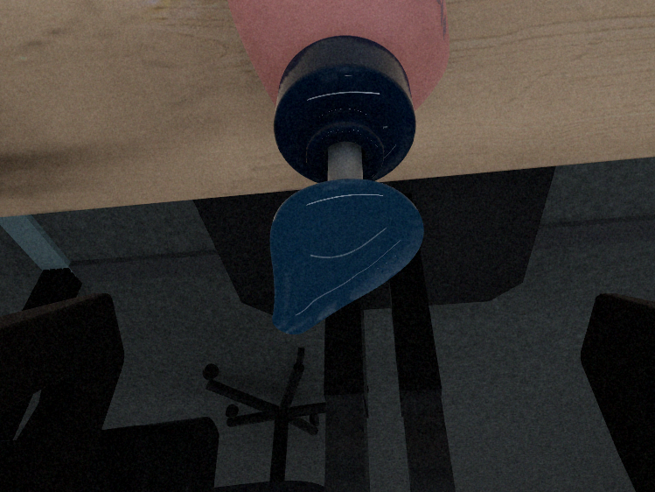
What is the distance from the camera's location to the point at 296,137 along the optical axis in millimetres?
120

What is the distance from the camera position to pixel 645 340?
0.222 feet

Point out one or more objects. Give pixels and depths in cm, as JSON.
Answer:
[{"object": "pink pump bottle", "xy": [340, 123], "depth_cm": 11.1}]

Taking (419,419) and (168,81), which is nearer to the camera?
(168,81)

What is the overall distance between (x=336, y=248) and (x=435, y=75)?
0.089 metres

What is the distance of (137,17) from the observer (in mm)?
229

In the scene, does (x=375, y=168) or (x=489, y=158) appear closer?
(x=375, y=168)

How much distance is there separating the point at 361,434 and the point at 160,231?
874 millimetres

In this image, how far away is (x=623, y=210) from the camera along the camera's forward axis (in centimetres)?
115.7

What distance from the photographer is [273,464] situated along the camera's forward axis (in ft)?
5.530

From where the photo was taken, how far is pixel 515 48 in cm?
23.7

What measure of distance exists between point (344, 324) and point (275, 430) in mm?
1279

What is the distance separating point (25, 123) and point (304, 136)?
23.3cm

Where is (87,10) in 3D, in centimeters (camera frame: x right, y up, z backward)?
(-11.4, 11.2, -22.6)

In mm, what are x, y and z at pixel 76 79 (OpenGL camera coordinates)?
(-134, 89, -253)

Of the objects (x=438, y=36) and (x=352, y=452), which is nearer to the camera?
(x=438, y=36)

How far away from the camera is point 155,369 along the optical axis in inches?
71.63

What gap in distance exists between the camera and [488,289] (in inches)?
39.48
